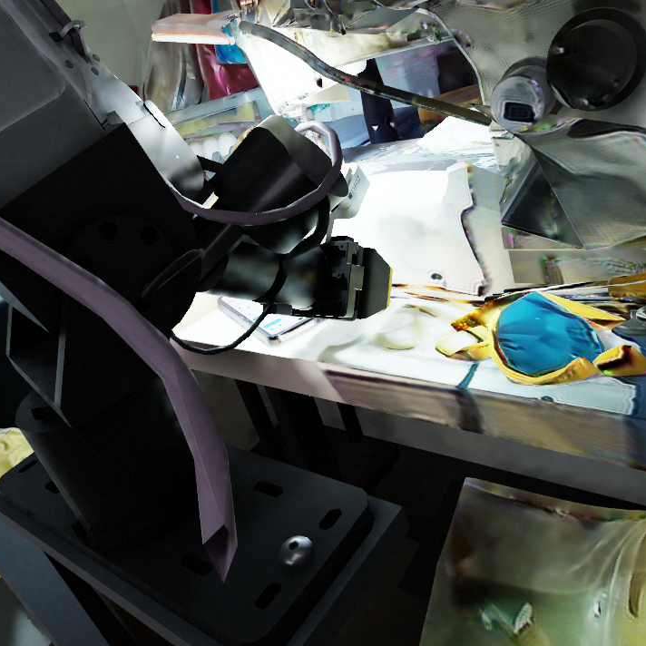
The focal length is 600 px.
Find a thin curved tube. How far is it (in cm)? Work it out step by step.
Pixel: (245, 28)
Edges: (238, 28), (448, 116)
Size in pixels = √((448 - 238)² + (116 - 28)²) = 228 px
True size ≈ 17.5 cm
Depth = focal length · true size / size in pixels = 600 · 17.5 / 228 = 46.1 cm
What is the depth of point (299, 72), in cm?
55.0
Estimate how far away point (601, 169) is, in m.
0.403
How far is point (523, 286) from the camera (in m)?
0.516
